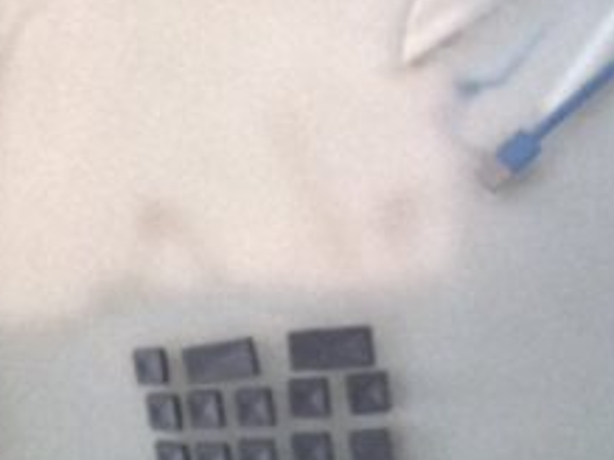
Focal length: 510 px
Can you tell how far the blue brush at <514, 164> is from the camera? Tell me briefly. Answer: The distance between the lens and the blue brush at <514, 164> is 18.8cm.
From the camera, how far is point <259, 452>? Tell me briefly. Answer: The z-distance from the camera to point <259, 452> is 20.4cm.
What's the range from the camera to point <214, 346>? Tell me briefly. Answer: Point <214, 346> appears at a camera distance of 21.3cm.
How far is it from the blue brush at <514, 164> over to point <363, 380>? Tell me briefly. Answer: A string stretched from the blue brush at <514, 164> to point <363, 380> would measure 10.5cm.
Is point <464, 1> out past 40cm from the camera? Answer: no
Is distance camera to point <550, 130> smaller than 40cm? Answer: yes
